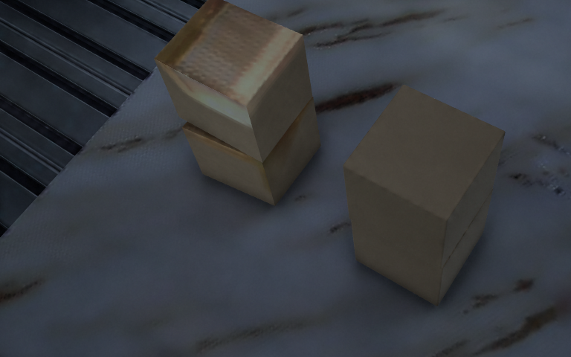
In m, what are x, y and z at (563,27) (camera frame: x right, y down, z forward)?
(0.207, -0.112, 0.556)

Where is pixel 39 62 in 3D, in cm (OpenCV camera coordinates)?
(-20.0, -9.4, 60.7)

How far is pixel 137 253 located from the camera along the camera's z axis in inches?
19.95

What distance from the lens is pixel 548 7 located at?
567mm

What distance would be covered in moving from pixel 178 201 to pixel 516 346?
0.24 m

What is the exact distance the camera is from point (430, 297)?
0.46m

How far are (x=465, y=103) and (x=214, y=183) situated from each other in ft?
0.61

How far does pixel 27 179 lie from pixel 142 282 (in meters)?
0.14

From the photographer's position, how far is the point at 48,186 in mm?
544

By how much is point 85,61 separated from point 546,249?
1.238 ft

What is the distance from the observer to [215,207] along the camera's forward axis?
517 millimetres

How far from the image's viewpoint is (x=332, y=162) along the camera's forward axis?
52.3 cm

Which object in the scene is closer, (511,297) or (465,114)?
(465,114)

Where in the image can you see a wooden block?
(222, 71)

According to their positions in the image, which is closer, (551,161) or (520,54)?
(551,161)

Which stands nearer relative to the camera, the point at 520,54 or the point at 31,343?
the point at 31,343

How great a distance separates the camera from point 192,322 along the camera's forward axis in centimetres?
47.7

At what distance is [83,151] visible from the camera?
1.822 feet
